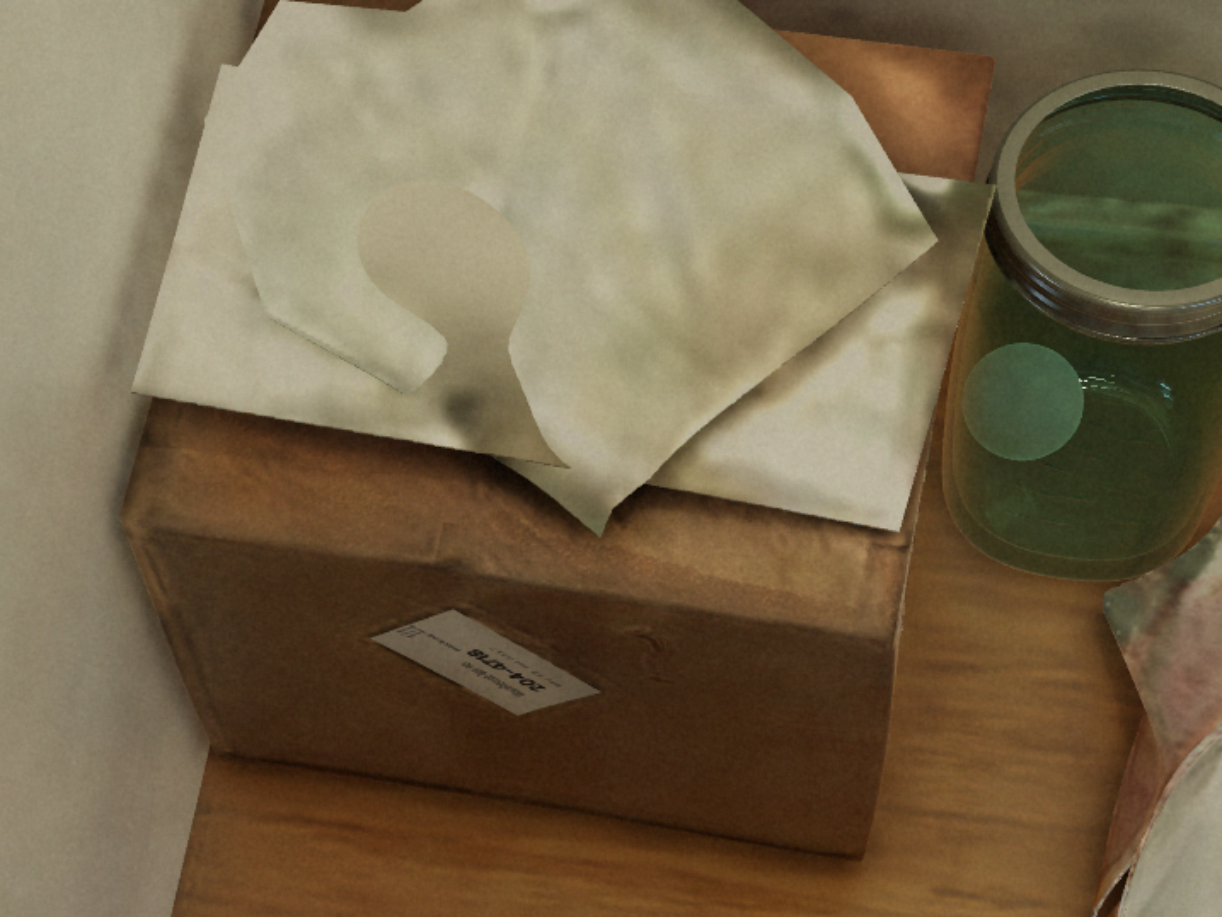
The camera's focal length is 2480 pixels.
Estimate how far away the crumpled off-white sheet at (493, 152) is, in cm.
74.0
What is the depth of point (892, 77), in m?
0.747
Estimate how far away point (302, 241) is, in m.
0.703
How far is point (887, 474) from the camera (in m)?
0.672
